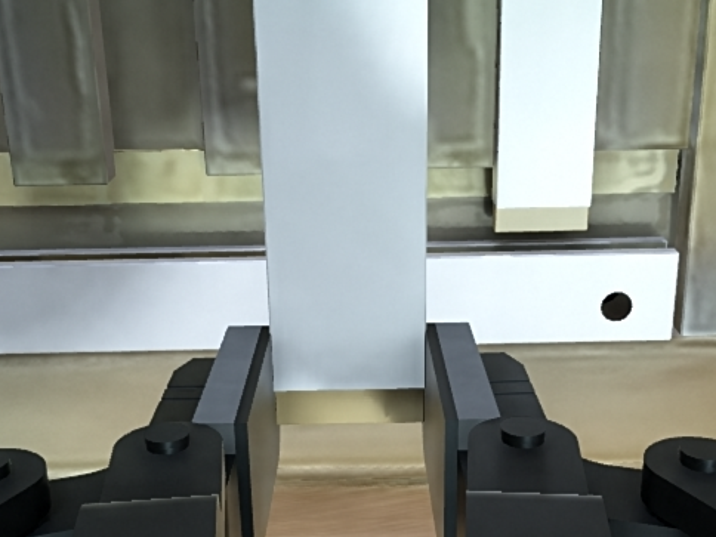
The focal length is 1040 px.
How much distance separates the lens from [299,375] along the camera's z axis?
0.152 meters

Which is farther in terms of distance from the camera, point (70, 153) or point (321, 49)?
point (70, 153)

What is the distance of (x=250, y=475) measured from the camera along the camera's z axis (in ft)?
0.405

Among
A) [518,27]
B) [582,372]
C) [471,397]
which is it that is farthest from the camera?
[582,372]

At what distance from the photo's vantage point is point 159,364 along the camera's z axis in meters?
0.263

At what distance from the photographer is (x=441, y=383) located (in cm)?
13.1

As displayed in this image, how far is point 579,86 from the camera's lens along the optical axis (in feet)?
0.792

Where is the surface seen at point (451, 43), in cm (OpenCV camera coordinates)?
(2.1, -5.1, 24.0)

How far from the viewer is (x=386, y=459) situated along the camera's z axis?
0.891 ft

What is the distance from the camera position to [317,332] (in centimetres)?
15.0

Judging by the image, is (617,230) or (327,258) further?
(617,230)

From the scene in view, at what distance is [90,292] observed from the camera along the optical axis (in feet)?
0.834

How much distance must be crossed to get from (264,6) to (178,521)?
73mm

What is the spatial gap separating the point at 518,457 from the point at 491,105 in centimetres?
14.8

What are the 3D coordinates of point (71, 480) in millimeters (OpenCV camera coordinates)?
(-32, 24, 117)

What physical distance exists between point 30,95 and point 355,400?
131 millimetres

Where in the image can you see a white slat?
(373, 369)

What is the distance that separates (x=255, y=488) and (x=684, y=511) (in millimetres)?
52
